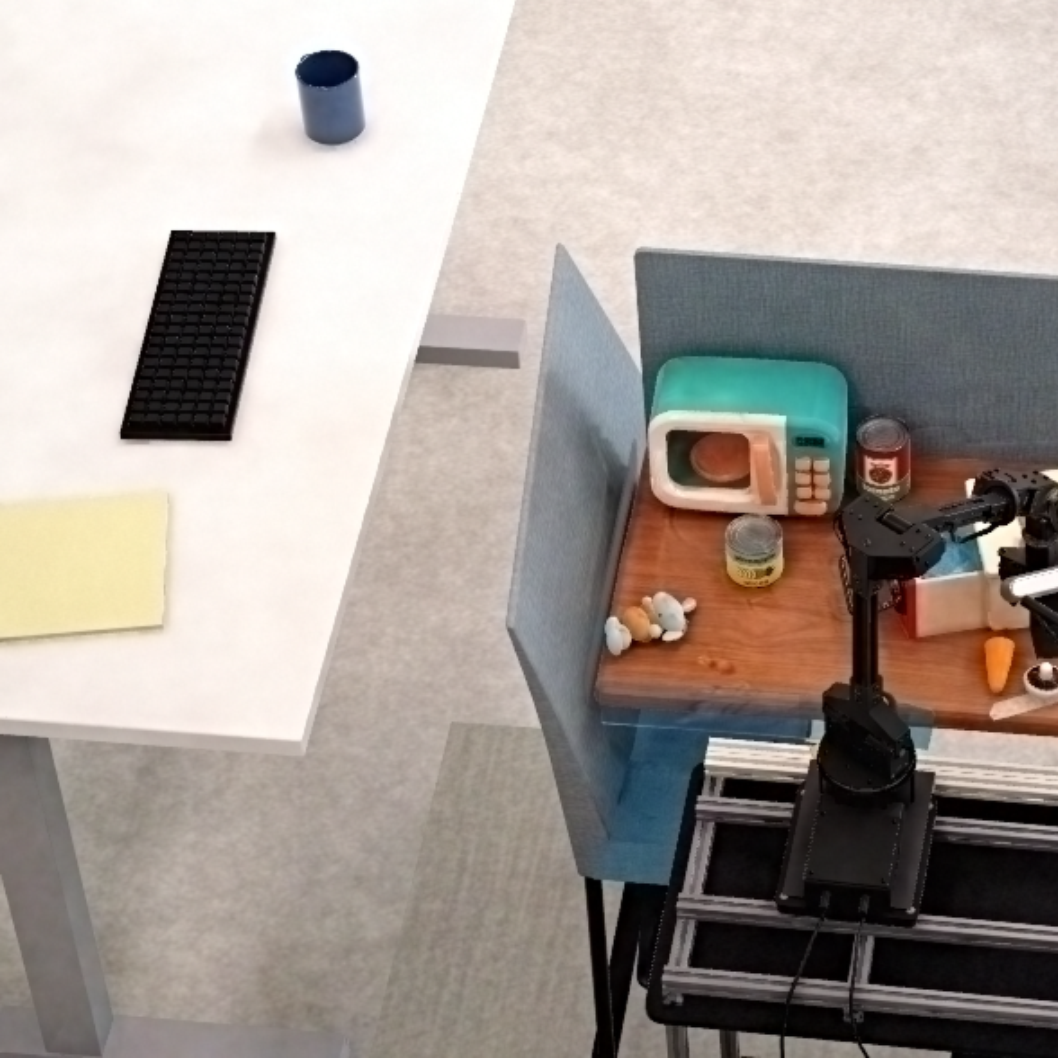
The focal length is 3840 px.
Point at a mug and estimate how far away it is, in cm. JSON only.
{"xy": [333, 112], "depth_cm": 477.6}
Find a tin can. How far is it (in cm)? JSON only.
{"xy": [758, 553], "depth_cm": 427.4}
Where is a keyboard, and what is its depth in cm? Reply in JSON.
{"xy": [193, 295], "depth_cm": 458.8}
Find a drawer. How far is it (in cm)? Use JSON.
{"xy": [936, 609], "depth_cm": 421.7}
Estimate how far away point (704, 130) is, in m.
5.951
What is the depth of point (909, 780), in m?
3.978
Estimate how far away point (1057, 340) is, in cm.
430.9
